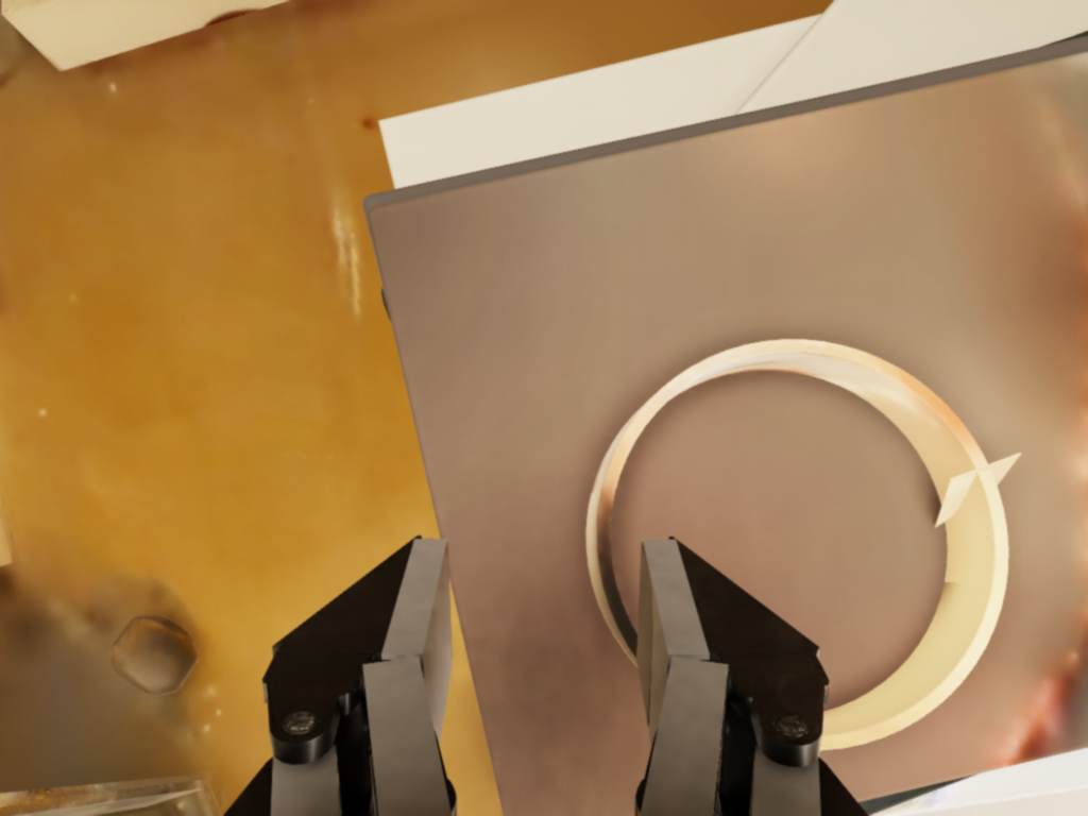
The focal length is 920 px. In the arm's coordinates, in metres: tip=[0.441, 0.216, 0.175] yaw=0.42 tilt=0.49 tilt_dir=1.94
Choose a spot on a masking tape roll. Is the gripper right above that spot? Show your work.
Masking tape roll: pixel (952, 646)
Spot straight below the gripper: (537, 588)
Gap right in the picture: about 0.103 m
Gap up in the picture: about -0.013 m
Picture right, in the arm's axes = (cos(yaw), sin(yaw)) = (cos(0.42), sin(0.42)) = (0.913, 0.408)
Picture up, in the arm's axes = (-sin(yaw), cos(yaw)) = (-0.408, 0.913)
Move = gap right * picture right + gap up * picture up = 0.103 * (0.913, 0.408) + (-0.013) * (-0.408, 0.913) = (0.099, 0.030) m
Goal = tip + move = (0.441, 0.216) + (0.099, 0.030) = (0.540, 0.246) m
Length of the move = sqrt(0.099^2 + 0.030^2) = 0.103 m
Lined up (within 0.02 m)? 0.103 >= 0.02, so no
